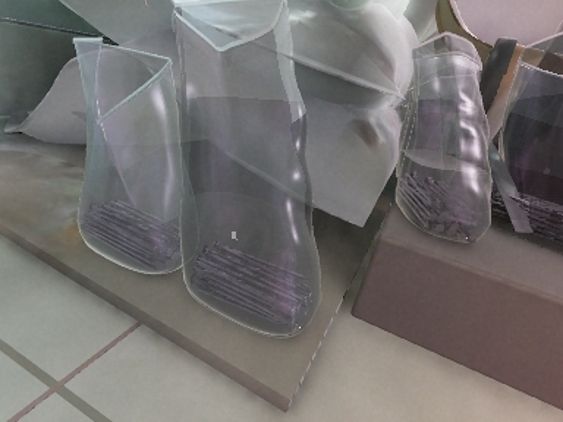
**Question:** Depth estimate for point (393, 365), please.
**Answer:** ~204 mm

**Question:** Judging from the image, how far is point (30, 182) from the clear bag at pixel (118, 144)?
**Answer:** ~179 mm

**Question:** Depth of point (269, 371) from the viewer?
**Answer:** ~171 mm

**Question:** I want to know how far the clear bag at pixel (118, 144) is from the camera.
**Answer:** ~202 mm

